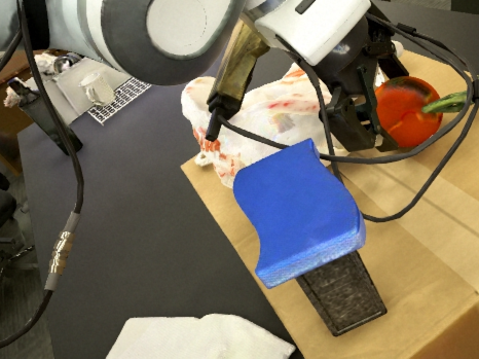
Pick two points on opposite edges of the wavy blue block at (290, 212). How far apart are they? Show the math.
True span ≈ 6.4 cm
Edges: (256, 228), (345, 188)
Apparent span = √((345 - 256)² + (228 - 188)²) = 98 px
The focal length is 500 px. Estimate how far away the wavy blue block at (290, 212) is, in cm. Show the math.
Depth = focal length · true span / apparent span = 500 · 6.4 / 98 = 32.7 cm
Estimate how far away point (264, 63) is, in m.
1.560
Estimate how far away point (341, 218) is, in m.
0.304
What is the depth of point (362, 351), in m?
0.396
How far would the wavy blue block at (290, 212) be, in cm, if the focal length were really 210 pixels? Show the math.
Depth = focal length · true span / apparent span = 210 · 6.4 / 98 = 13.7 cm
